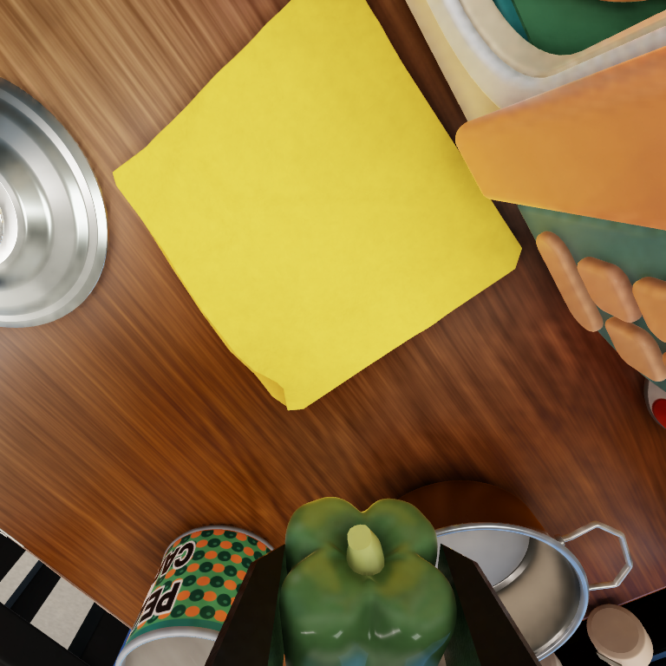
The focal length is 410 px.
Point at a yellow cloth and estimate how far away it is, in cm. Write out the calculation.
Location: (275, 199)
Edge pixels: (223, 66), (407, 340)
Span in pixels = sqrt((407 - 223)^2 + (340 - 66)^2) = 330 px
Real span ≈ 11.2 cm
Depth = focal length * real span / span in pixels = 410 * 11.2 / 330 = 13.9 cm
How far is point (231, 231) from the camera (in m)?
0.14
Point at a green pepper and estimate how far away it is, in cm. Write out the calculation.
Location: (386, 573)
Edge pixels: (283, 581), (448, 581)
Span in pixels = 448 - 283 = 165 px
Real span ≈ 4.0 cm
Depth = focal length * real span / span in pixels = 410 * 4.0 / 165 = 9.9 cm
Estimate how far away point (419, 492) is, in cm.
18.7
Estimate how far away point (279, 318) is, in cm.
15.6
